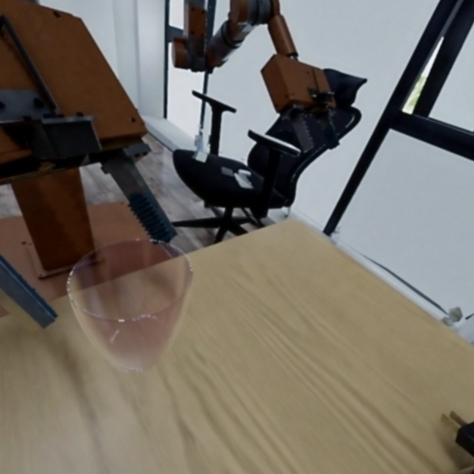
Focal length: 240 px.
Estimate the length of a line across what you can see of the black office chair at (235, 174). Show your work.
Real size ≈ 62.1 cm
Edge pixels: (172, 160), (296, 188)
Size in pixels = √((296 − 172)² + (188 − 160)²) = 127 px
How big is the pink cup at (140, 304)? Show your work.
Real size ≈ 10.3 cm
Edge pixels: (110, 243), (166, 355)
Size in pixels = √((166 − 110)² + (355 − 243)²) = 125 px
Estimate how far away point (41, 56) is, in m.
0.147
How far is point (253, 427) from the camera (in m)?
0.193
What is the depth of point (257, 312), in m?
0.282
